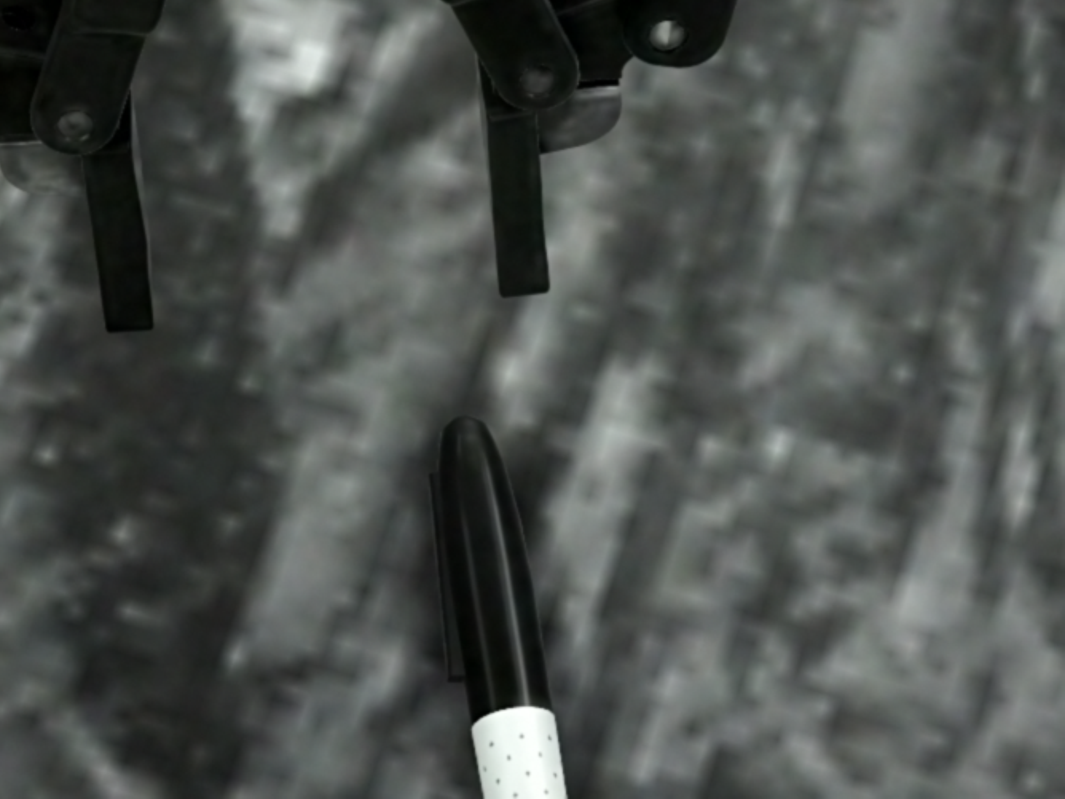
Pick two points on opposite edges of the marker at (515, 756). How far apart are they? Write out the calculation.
Actual span ≈ 1.2 cm
Opposite edges: (478, 762), (559, 750)
Apparent span = √((559 - 478)² + (762 - 750)²) = 82 px
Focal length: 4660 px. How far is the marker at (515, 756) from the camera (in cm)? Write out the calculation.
Depth = focal length · actual span / apparent span = 4660 · 1.2 / 82 = 68.2 cm
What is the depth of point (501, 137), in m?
0.64
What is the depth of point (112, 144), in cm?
63.7
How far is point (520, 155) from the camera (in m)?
0.64
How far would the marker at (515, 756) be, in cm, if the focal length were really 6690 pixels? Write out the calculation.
Depth = focal length · actual span / apparent span = 6690 · 1.2 / 82 = 97.9 cm
